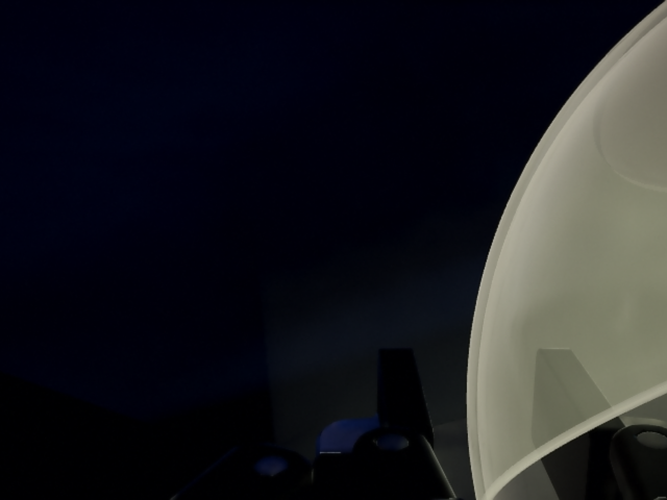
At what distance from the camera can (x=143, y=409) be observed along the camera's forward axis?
1.103 feet

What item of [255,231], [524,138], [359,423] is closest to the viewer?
[359,423]

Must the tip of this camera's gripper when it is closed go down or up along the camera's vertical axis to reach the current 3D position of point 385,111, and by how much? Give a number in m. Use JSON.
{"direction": "up", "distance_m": 0.062}

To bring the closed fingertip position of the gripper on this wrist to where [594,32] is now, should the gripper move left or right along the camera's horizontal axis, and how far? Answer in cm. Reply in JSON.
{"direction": "right", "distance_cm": 2.8}

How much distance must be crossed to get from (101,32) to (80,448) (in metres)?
0.20

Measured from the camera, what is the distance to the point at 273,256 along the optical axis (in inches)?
9.43

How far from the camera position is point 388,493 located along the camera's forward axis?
108mm

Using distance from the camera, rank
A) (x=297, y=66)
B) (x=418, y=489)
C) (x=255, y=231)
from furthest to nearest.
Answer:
(x=255, y=231) → (x=297, y=66) → (x=418, y=489)

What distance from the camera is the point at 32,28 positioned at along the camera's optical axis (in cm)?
15.3

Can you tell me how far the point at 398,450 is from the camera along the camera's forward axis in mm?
119

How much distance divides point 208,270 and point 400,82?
0.09 meters

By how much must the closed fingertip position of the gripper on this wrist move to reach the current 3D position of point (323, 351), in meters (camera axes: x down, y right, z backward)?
(0.009, -0.032, -0.140)

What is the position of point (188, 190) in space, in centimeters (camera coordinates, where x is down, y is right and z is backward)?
(-1.5, -3.6, -20.4)

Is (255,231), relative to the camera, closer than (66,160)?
No

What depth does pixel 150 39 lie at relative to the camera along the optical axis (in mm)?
159

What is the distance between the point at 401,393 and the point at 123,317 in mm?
142

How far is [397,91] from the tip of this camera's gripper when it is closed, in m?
0.07

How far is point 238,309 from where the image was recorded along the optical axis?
26.7 cm

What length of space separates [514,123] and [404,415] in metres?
0.09

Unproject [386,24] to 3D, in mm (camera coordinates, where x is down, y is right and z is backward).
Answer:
(-45, 11, -163)

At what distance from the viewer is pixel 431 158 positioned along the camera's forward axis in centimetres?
20.6

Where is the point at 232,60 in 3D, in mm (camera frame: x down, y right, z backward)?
(-39, -21, -167)

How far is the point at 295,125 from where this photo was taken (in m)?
0.19

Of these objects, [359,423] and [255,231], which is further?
[255,231]

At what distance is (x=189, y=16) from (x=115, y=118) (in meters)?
0.03

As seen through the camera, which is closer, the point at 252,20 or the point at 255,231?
the point at 252,20
